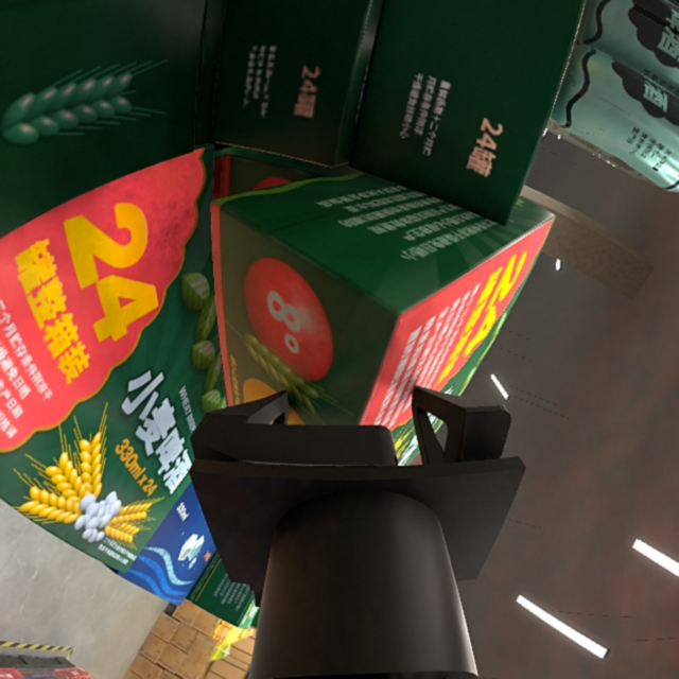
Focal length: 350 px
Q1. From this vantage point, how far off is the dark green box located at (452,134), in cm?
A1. Estimated at 18.7 cm.

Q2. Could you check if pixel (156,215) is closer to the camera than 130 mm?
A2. No

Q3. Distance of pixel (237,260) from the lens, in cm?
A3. Somewhere near 17.1 cm.

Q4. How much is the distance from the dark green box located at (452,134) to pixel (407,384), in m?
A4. About 0.157 m apart.

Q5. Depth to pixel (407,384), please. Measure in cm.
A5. Around 17.9 cm.

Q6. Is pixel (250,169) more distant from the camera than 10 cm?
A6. Yes

